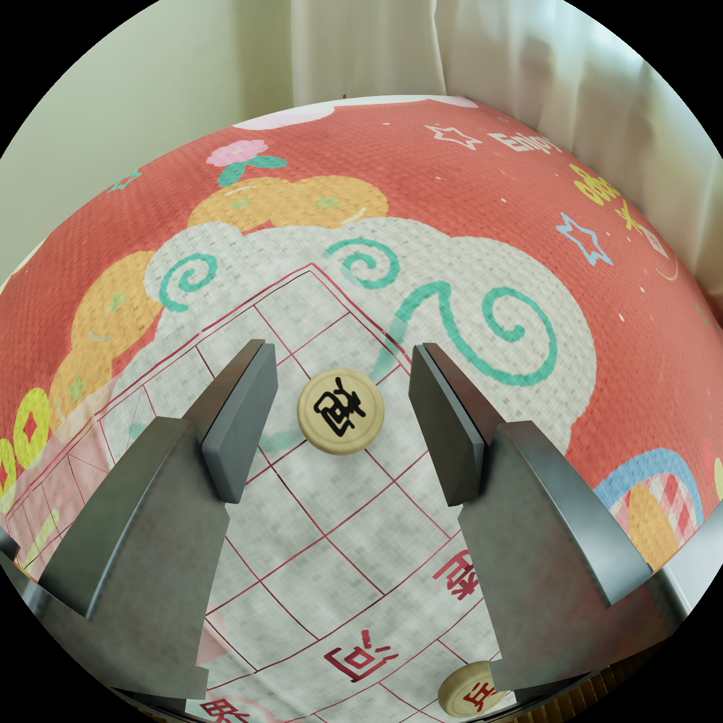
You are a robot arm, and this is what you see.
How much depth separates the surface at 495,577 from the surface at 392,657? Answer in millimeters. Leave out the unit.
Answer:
30
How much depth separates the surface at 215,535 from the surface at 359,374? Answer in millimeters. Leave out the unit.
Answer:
56
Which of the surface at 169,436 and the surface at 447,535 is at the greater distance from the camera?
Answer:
surface at 447,535
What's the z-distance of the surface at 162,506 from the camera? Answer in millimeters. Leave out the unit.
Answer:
25
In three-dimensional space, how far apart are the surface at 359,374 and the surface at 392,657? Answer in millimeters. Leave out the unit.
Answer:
106
